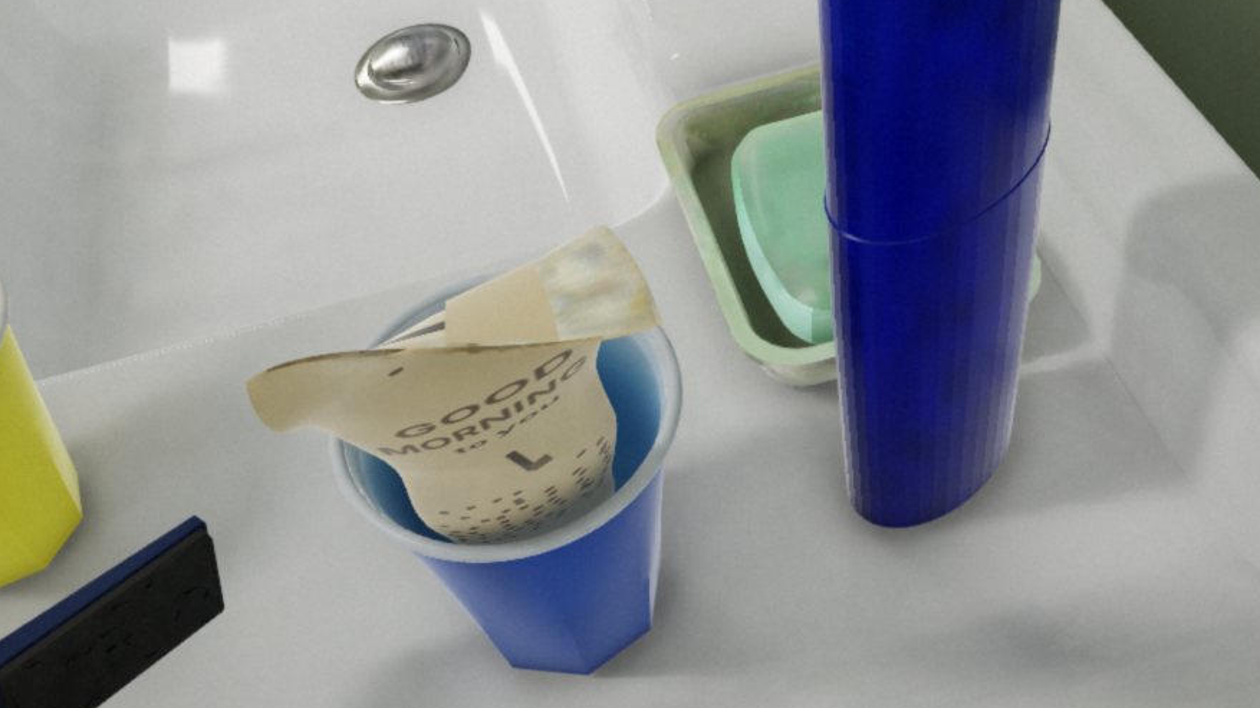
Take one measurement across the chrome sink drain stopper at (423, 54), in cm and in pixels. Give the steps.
Physical span ≈ 4.9 cm
Edge pixels: (369, 72), (455, 44)
Span in the image = √((455 − 369)² + (72 − 44)²) = 90 px
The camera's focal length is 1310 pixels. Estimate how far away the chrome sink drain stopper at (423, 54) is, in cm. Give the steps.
Depth = focal length × physical span ÷ span in the image = 1310 × 4.9 ÷ 90 = 71.3 cm
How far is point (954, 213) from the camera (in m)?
0.246
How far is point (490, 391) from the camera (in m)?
0.182
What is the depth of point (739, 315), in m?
0.353
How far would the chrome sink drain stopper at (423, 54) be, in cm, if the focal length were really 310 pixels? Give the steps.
Depth = focal length × physical span ÷ span in the image = 310 × 4.9 ÷ 90 = 16.9 cm
